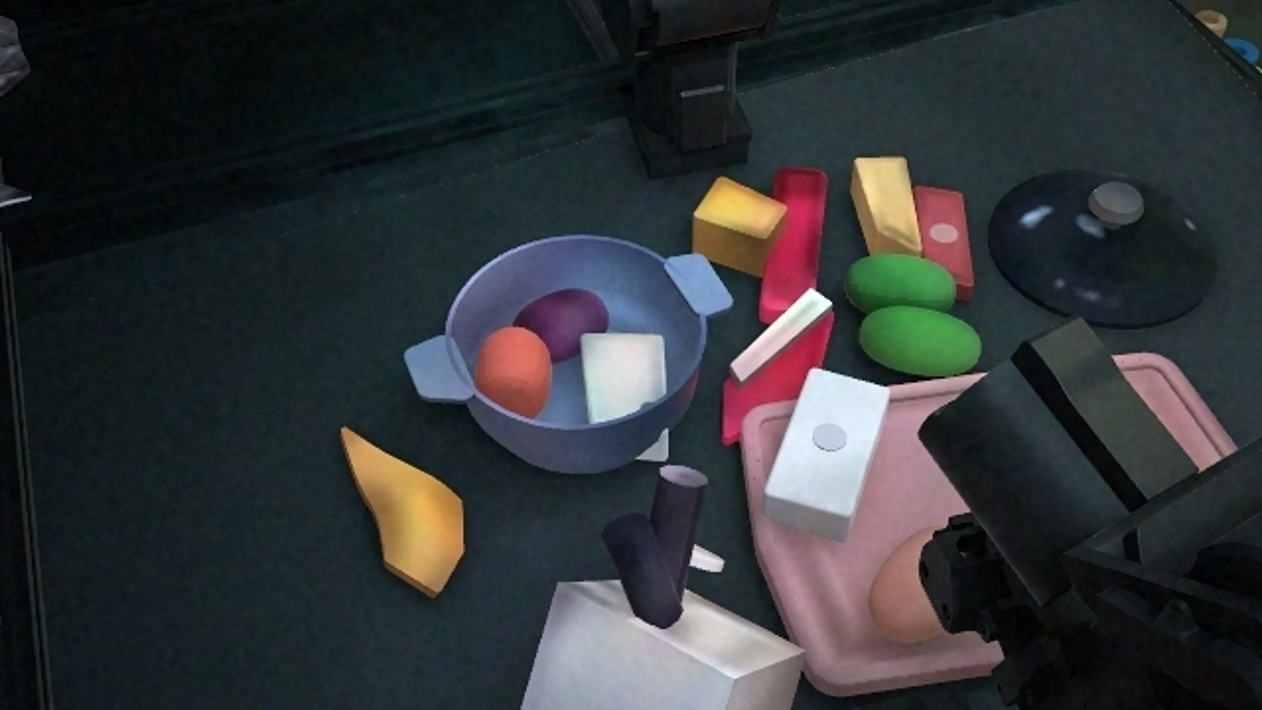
Q1. Find the true width of the white block at (833,480). No need to be exact.
A1. My estimate is 0.04 metres.

Q2. Is the dark cylinder at (675,531) nearer to the camera than the flat red slab at (773,355), or the other way round?
A2. The dark cylinder is closer to the camera.

